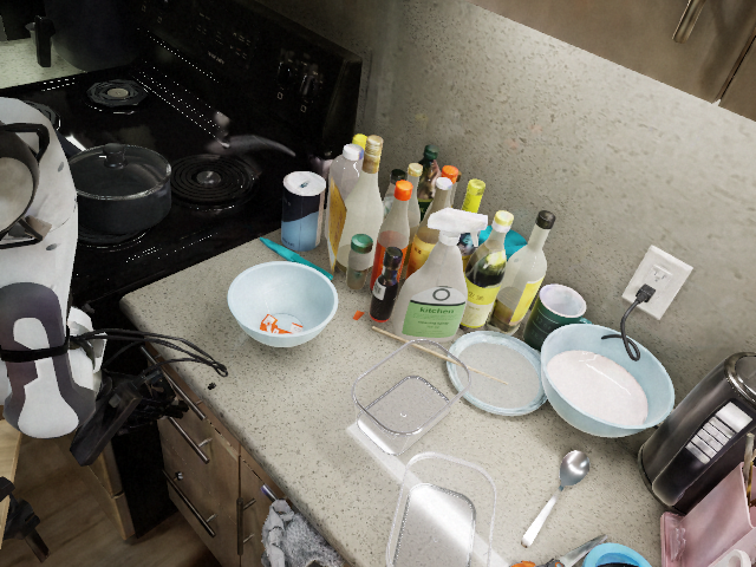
Input: Roughly how long would you say the clear container seen at <428, 369> is, in centimeters? Reply in plain English.
Output: Estimated 19.5 cm.
Input: Edge to edge, how wide is the clear container seen at <428, 369>, in centimeters? Reply in plain English.
Output: Probably around 12.8 cm.
Input: Could you work out the distance between the blue bowl seen at <553, 344> and the spray bottle seen at <443, 279>, in centimeters? Reply in plain English.
Output: I get 22.7 cm.
Input: What's the depth of the bottle seen at <519, 274> in this frame, in centimeters? Reply in plain English.
Output: It's roughly 102.5 cm from the lens.
Input: ok so the blue bowl seen at <553, 344> and the drawer seen at <190, 489>, which one is further away from the camera in this shot
Reply in plain English.
Output: The drawer, by depth.
